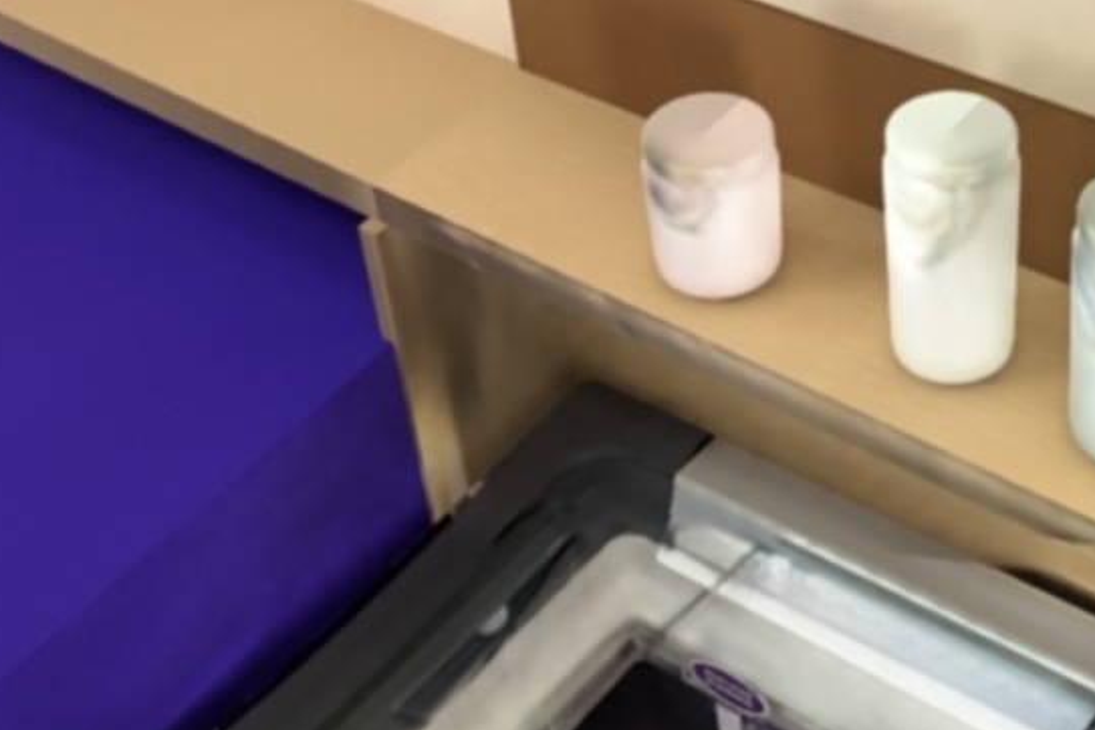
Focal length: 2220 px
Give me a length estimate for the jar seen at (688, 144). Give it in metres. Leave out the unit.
0.13
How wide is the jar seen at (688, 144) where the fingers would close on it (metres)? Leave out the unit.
0.08
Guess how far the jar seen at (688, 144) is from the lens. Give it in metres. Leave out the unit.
1.33
